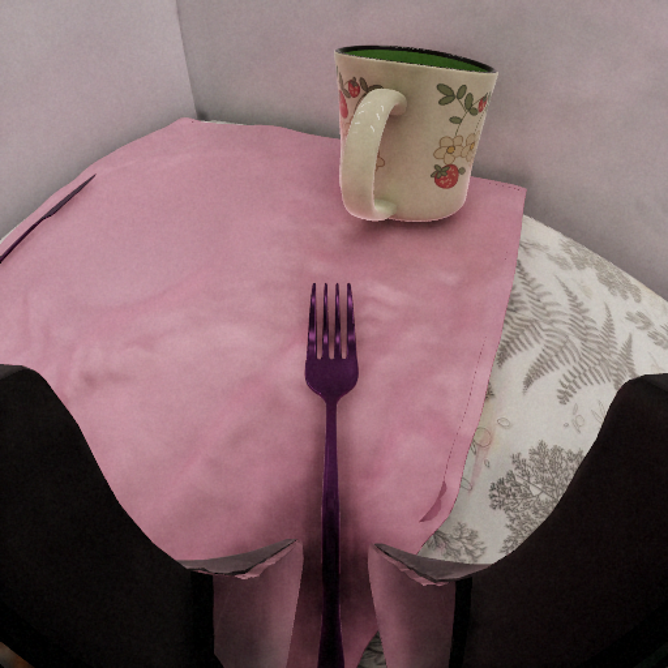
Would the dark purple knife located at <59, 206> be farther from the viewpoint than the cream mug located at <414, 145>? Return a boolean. true
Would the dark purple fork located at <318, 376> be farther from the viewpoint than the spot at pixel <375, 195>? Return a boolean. false
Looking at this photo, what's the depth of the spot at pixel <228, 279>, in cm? Its depth is about 18.6 cm.
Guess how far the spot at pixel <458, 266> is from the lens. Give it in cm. The depth is 19.4 cm.
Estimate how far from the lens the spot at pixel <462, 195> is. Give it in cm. About 21.1 cm from the camera.
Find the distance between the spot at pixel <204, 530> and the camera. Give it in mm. Estimated at 113 mm.
